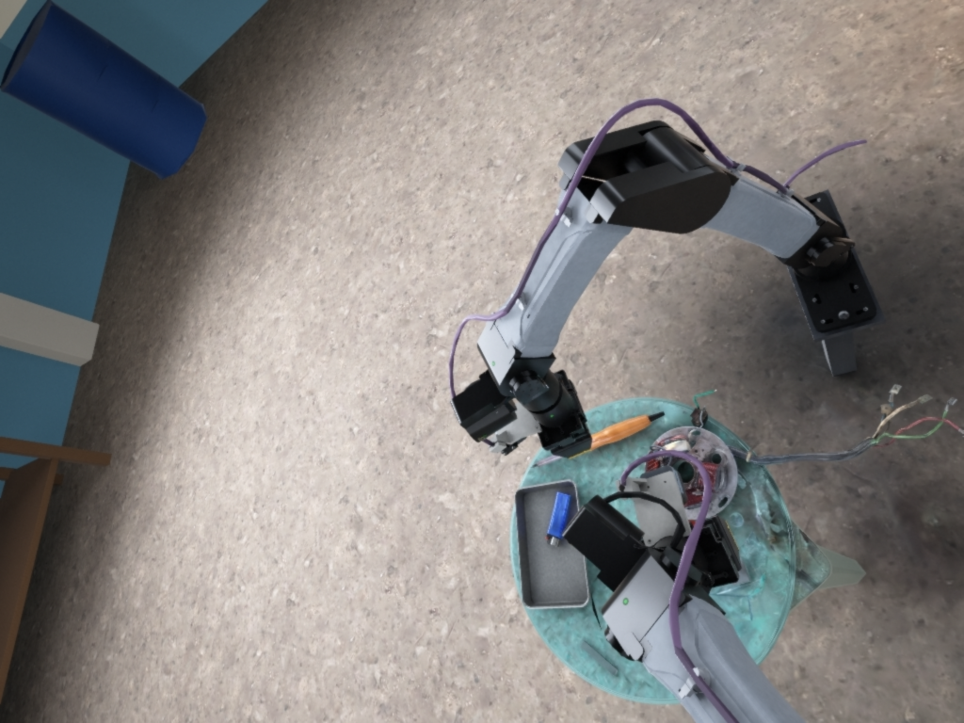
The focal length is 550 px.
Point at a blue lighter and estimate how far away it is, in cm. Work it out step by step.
Position in the image: (565, 504)
Edges: (552, 544), (565, 494)
Size in the image = sqrt((565 - 552)**2 + (544 - 494)**2) = 52 px
True size ~ 8.0 cm
Depth = focal length * true size / size in the image = 550 * 8.0 / 52 = 84.6 cm
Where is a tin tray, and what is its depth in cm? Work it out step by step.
Position in the image: (547, 566)
Edges: (545, 483), (557, 608)
Size in the image = sqrt((557 - 545)**2 + (608 - 483)**2) = 126 px
True size ~ 18.5 cm
Depth = focal length * true size / size in the image = 550 * 18.5 / 126 = 80.8 cm
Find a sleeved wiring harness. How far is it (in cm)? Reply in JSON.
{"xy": [870, 442], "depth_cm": 67.4}
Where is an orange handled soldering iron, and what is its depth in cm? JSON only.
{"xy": [628, 425], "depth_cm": 82.9}
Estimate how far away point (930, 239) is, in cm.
109.8
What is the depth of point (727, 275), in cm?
131.0
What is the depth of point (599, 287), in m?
1.502
